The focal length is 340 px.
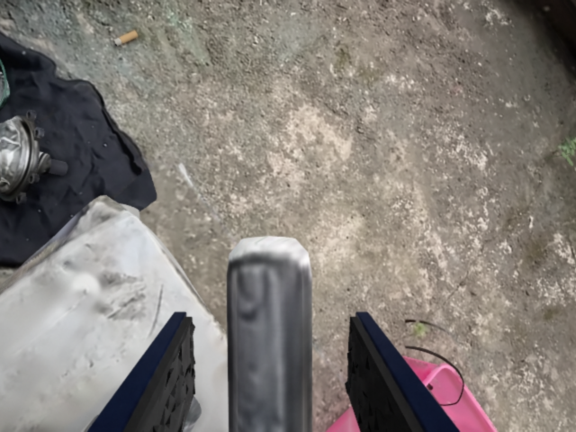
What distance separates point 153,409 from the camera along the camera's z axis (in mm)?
64

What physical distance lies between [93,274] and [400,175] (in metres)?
0.67

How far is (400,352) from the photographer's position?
2.424 feet

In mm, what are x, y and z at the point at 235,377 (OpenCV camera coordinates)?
(-15, 45, 93)

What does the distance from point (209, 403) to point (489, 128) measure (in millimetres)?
933

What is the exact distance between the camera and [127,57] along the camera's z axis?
0.64 meters

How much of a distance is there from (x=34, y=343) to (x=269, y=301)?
364mm

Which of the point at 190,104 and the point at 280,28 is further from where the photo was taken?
the point at 280,28

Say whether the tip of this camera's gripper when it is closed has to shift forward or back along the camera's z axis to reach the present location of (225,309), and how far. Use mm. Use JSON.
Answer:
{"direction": "forward", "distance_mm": 527}

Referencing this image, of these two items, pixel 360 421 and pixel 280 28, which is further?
pixel 280 28

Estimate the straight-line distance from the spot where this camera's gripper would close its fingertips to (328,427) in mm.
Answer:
676

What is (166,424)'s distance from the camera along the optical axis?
0.07 metres

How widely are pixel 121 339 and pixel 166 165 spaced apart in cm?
36.6

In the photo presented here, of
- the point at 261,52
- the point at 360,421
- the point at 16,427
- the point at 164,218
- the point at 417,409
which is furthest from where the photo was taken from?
the point at 261,52

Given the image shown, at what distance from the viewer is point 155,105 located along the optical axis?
641mm

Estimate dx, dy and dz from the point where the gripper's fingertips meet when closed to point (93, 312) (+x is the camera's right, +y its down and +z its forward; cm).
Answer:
(-20.3, 6.1, 24.5)

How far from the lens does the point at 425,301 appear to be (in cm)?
77.7

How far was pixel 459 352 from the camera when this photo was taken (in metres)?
0.79

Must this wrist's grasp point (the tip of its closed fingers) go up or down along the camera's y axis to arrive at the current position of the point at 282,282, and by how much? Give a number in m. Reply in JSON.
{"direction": "up", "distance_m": 0.025}

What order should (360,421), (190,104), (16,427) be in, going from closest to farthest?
(360,421) → (16,427) → (190,104)

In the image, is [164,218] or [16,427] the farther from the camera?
[164,218]

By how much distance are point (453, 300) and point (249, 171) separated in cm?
55.2

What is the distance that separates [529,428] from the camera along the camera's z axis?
82.0cm

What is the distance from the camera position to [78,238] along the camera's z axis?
36.3 cm

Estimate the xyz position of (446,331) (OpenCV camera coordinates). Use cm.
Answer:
(35.6, 26.1, 78.5)

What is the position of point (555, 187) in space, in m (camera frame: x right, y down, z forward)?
(0.728, -0.078, 0.968)

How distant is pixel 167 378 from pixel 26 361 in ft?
1.18
